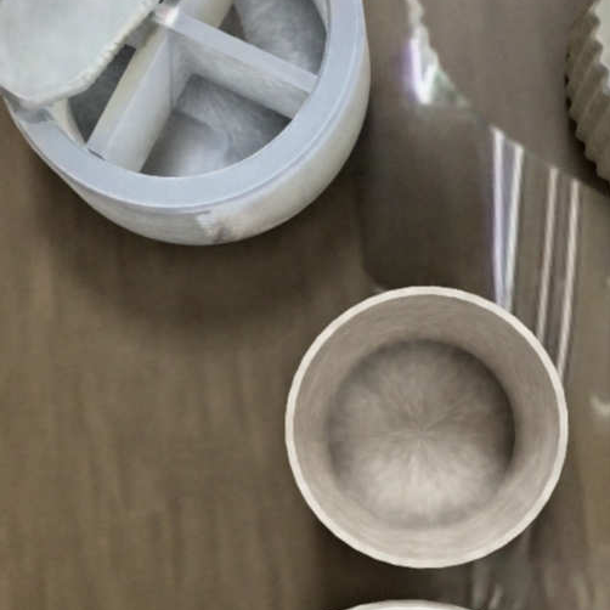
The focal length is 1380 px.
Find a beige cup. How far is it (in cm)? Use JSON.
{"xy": [466, 444], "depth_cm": 32.5}
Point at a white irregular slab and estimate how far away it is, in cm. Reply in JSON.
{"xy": [88, 3], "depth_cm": 29.0}
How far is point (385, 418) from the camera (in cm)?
32.7
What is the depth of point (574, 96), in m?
0.32
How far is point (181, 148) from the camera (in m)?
0.33
